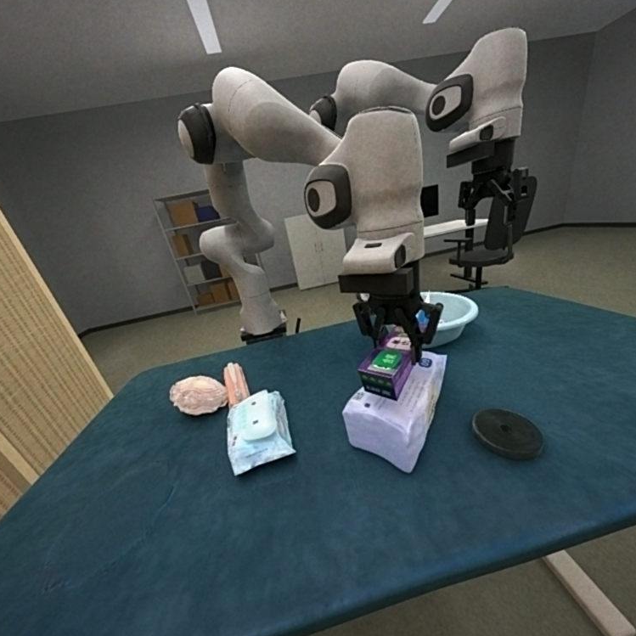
Checking: how far is the orange pink toothbrush case at [229, 381] from my camera right now?
a: 0.295 metres b: 0.643 metres
-> b
Given the black round disc at [527, 440] and the pink bath puff at [185, 391], return the one farther from the camera.
a: the black round disc b: the pink bath puff
-> b
Okay, how far behind pixel [380, 583] does pixel [599, 483] sit?
a: 0.028 metres b: 0.049 metres
-> b
I'm trying to figure out how much farther back pixel [478, 173] is than the purple toothpaste box at [384, 360]. Any idea?
a: 0.185 metres b: 0.087 metres c: 0.270 metres d: 0.127 metres
-> a
